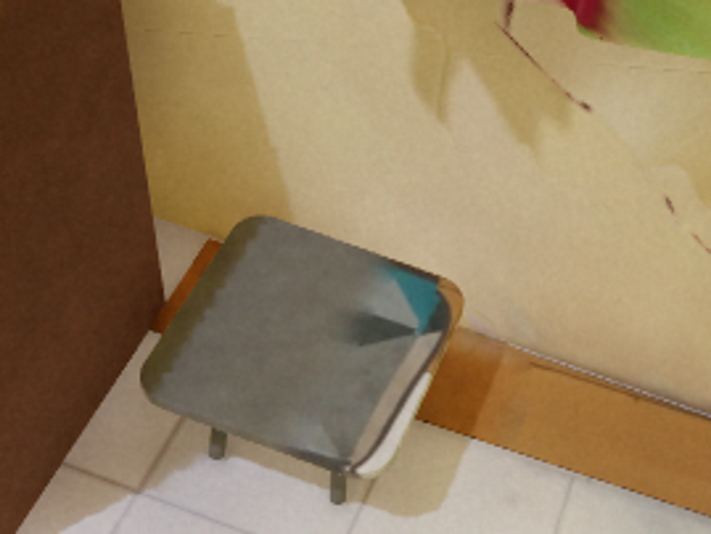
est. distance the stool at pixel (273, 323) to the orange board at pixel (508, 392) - 0.42 metres
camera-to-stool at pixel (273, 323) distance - 1.75 metres
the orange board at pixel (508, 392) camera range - 1.91 metres
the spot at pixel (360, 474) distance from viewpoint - 1.59 metres
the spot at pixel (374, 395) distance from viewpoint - 1.67 metres
